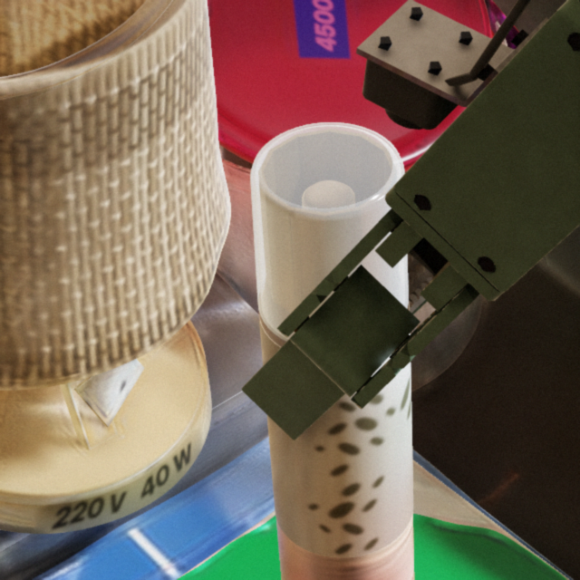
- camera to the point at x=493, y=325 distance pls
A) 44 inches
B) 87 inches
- A
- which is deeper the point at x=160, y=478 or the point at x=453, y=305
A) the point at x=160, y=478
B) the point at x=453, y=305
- A
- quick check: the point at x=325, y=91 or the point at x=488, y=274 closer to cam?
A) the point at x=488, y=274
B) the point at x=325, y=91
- A
